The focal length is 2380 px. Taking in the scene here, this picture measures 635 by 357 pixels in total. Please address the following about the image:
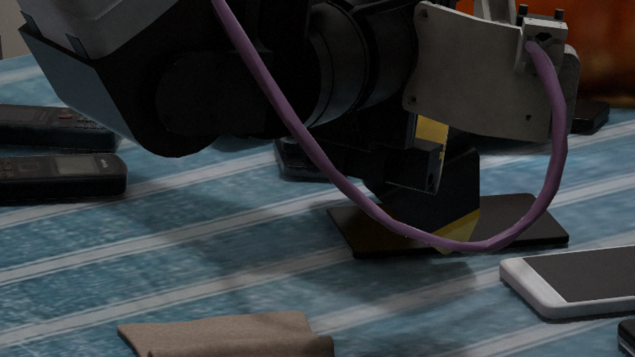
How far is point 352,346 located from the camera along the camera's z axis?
1229 mm

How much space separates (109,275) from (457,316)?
0.642ft

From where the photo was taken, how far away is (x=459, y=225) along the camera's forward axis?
51.60 inches

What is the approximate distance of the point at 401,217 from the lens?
4.260 ft

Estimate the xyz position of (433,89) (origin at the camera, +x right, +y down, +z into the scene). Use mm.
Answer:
(54, -41, 1100)

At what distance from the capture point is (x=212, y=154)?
1.505 meters

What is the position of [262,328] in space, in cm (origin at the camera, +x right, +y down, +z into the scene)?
(-2.9, 7.8, 123.5)

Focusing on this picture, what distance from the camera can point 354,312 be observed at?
1.273 metres

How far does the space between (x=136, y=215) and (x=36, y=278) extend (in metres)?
0.111

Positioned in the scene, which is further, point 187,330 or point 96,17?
point 187,330

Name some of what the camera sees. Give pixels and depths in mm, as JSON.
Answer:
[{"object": "black keypad phone", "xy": [21, 182], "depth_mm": 1409}, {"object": "white smartphone", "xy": [559, 273], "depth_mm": 1304}]

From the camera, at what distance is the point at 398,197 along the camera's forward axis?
1294 mm

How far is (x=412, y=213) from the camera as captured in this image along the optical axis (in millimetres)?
1300

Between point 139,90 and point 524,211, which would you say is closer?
point 139,90

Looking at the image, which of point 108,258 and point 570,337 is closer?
point 570,337

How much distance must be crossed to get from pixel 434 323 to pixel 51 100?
42.8cm

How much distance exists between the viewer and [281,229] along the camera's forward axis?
4.554 feet

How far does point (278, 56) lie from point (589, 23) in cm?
60.6
